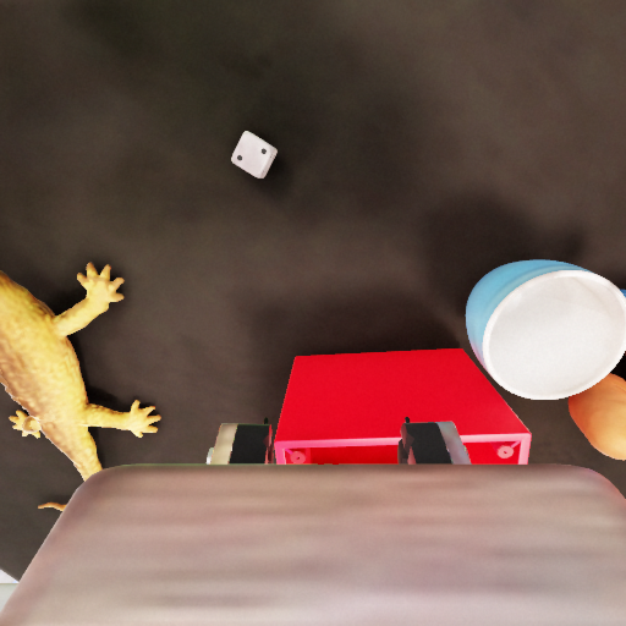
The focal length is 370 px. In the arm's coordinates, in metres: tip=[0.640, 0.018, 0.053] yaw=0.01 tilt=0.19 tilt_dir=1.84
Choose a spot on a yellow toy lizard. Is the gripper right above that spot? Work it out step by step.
Yellow toy lizard: pixel (42, 344)
Spot straight below the gripper: (334, 312)
Error right in the picture ≈ -0.157 m
Error up in the picture ≈ -0.009 m
Picture right, in the arm's axes = (cos(yaw), sin(yaw)) = (cos(0.01), sin(0.01)) = (1.000, 0.010)
Picture up, in the arm's axes = (-sin(yaw), cos(yaw)) = (-0.010, 1.000)
Move = error right × picture right + error up × picture up = -0.157 × (1.000, 0.010) + (-0.009) × (-0.010, 1.000) = (-0.157, -0.011) m
New position = tip + move = (0.640, 0.018) + (-0.157, -0.011) = (0.483, 0.007) m
Length of the move = √((-0.157)² + (-0.011)²) = 0.157 m
Lined up (within 0.02 m)? 0.157 ≥ 0.02, so no
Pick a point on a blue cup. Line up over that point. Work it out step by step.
Blue cup: pixel (571, 322)
Spot straight below the gripper: (334, 312)
Error right in the picture ≈ 0.116 m
Error up in the picture ≈ 0.007 m (as if seen from straight overhead; perspective puts the point's pixel below the landing spot)
Picture right, in the arm's axes = (cos(yaw), sin(yaw)) = (cos(0.01), sin(0.01)) = (1.000, 0.010)
Picture up, in the arm's axes = (-sin(yaw), cos(yaw)) = (-0.010, 1.000)
Move = error right × picture right + error up × picture up = 0.116 × (1.000, 0.010) + 0.007 × (-0.010, 1.000) = (0.116, 0.008) m
New position = tip + move = (0.640, 0.018) + (0.116, 0.008) = (0.756, 0.026) m
Length of the move = √(0.116² + 0.008²) = 0.116 m
Lined up already (within 0.02 m)? 0.116 ≥ 0.02, so no
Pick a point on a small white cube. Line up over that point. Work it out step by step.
Small white cube: pixel (243, 155)
Spot straight below the gripper: (334, 312)
Error right in the picture ≈ -0.044 m
Error up in the picture ≈ 0.084 m
Picture right, in the arm's axes = (cos(yaw), sin(yaw)) = (cos(0.01), sin(0.01)) = (1.000, 0.010)
Picture up, in the arm's axes = (-sin(yaw), cos(yaw)) = (-0.010, 1.000)
Move = error right × picture right + error up × picture up = -0.044 × (1.000, 0.010) + 0.084 × (-0.010, 1.000) = (-0.045, 0.084) m
New position = tip + move = (0.640, 0.018) + (-0.045, 0.084) = (0.595, 0.102) m
Length of the move = √((-0.045)² + 0.084²) = 0.095 m
Lined up already (within 0.02 m)? 0.095 ≥ 0.02, so no
